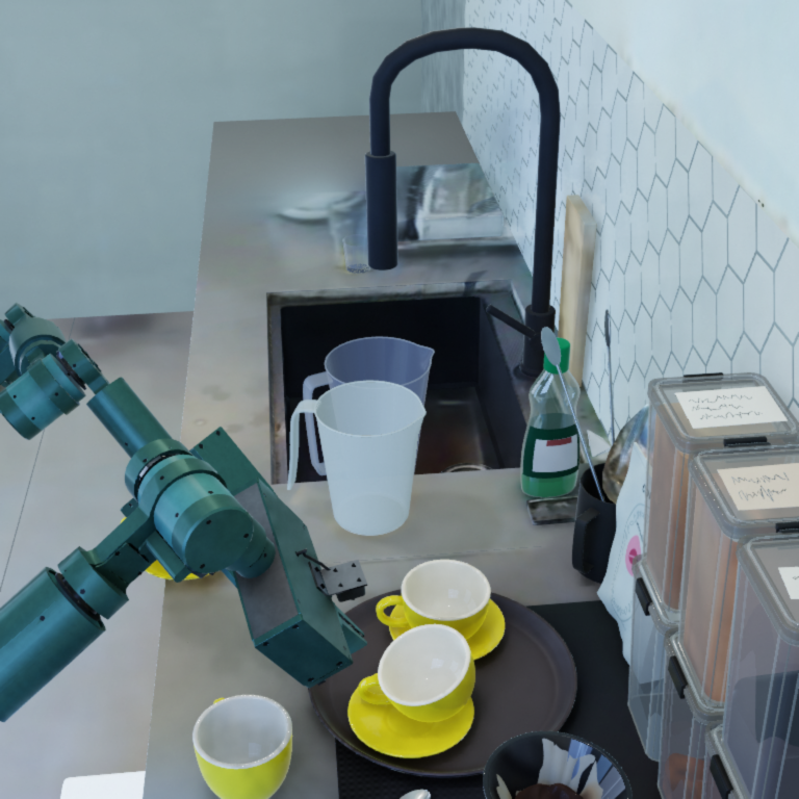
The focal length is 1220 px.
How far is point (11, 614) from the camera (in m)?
0.807
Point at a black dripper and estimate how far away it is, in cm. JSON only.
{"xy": [523, 748], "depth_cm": 95.3}
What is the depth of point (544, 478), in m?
1.542
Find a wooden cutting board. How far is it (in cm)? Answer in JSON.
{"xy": [574, 329], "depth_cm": 174.5}
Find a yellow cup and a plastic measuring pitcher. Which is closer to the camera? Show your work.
Yellow cup: at (440, 679), depth ≈ 123.5 cm
Plastic measuring pitcher: at (371, 472), depth ≈ 143.5 cm
Depths: 123.5 < 143.5
Closer: yellow cup
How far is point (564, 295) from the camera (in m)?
1.797
